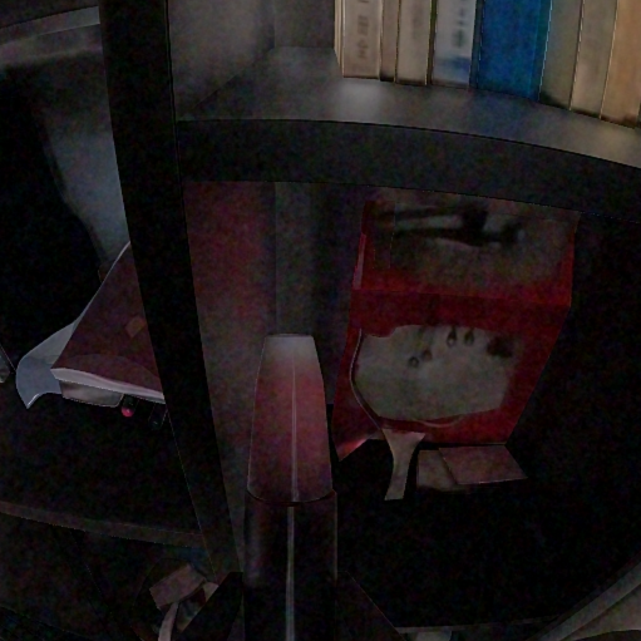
The red-tipped tube located at (272, 632) is at a depth of 0.092 metres.
The depth gap between the surface at (620, 30) and the farther surface at (413, 398) is 0.273 metres.
In camera coordinates, the surface at (392, 380) has a depth of 0.394 metres.
Relative to the camera, the surface at (626, 108) sits at a depth of 0.148 metres.
The picture puts the surface at (295, 597) at a depth of 0.093 metres.
The surface at (425, 381) sits 0.393 metres from the camera.
The camera sees the surface at (487, 310) at a depth of 0.353 metres.
